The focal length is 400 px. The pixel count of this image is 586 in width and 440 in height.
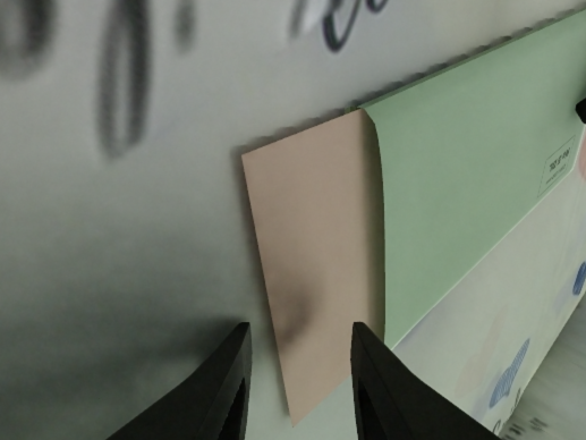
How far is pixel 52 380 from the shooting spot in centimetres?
8.2

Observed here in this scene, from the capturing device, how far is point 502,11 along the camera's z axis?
0.15 m

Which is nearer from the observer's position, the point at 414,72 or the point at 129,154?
the point at 129,154

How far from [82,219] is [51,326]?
2.2 centimetres

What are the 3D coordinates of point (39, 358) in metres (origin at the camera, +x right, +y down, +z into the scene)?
(-0.049, 0.027, 0.078)

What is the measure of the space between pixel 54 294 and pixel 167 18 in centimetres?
5.5

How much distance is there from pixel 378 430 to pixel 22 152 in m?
0.09

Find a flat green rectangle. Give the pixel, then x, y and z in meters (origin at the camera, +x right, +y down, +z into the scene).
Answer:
(480, 180), at (0.080, -0.017, 0.167)

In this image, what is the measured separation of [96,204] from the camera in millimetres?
76

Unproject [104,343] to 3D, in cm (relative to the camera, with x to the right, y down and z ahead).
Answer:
(-4.0, 2.6, 8.6)

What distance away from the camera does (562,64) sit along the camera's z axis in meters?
0.18

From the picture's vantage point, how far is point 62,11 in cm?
6.3

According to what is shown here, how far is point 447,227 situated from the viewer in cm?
16.0

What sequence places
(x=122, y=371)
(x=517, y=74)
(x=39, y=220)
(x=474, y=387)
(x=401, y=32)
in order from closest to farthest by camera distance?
1. (x=39, y=220)
2. (x=122, y=371)
3. (x=401, y=32)
4. (x=517, y=74)
5. (x=474, y=387)

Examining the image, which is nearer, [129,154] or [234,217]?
[129,154]

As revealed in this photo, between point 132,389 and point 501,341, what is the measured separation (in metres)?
0.33

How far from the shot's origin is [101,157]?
73 millimetres

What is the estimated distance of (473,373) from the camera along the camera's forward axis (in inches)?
12.03
